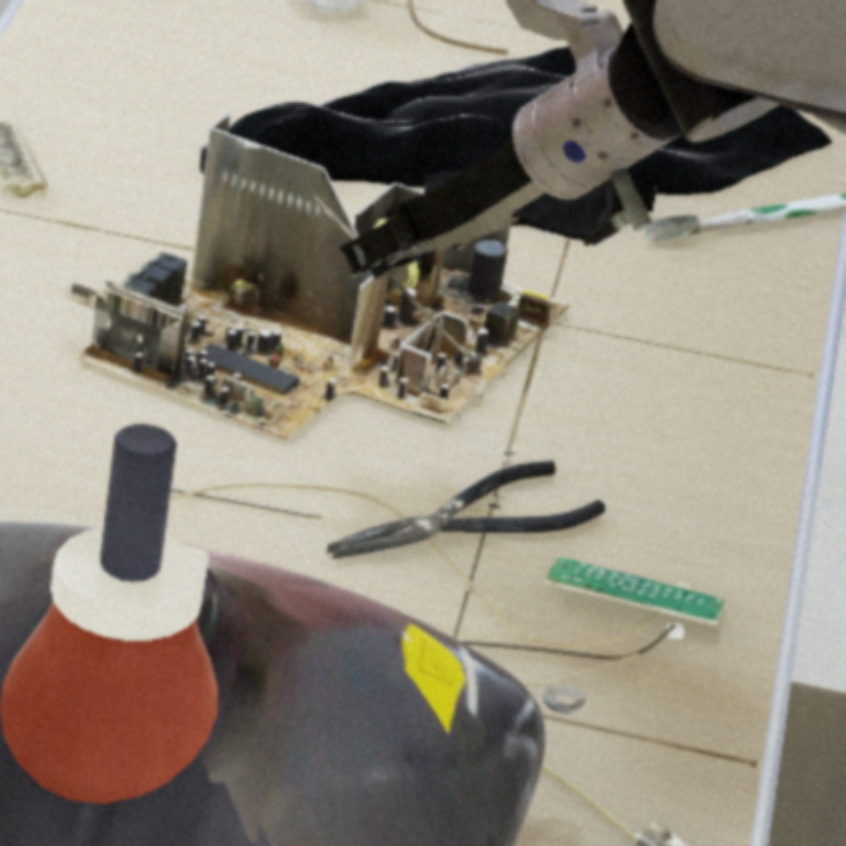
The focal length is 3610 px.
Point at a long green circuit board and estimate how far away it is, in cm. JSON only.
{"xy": [666, 601], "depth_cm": 197.0}
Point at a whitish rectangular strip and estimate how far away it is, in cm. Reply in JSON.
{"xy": [15, 157], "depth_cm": 232.6}
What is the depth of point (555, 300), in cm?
225.4
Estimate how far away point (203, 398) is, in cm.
211.4
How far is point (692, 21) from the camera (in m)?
1.78
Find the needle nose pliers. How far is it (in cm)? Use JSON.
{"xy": [418, 527], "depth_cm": 201.1}
